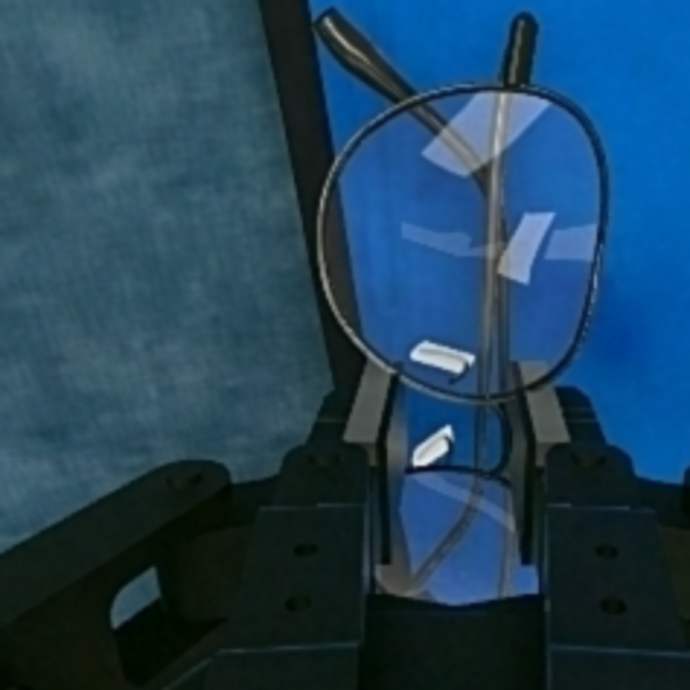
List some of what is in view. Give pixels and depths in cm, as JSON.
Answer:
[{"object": "eyeglasses", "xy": [441, 208], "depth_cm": 13.1}]

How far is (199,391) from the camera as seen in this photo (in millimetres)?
199

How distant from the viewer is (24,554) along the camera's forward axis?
9.7 centimetres

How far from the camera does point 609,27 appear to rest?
158 millimetres

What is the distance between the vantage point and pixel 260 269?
0.604 ft

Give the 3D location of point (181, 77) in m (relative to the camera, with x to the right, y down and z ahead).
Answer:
(-0.029, -0.049, 0.164)

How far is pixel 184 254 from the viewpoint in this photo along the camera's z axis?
0.597 ft

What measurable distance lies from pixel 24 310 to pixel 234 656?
13.7cm

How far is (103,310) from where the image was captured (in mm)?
188

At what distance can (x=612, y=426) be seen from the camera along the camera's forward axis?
206mm

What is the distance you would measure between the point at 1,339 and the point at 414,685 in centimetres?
14.5

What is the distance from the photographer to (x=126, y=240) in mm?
180

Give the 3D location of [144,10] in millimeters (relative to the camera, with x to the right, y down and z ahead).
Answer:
(-35, -59, 158)
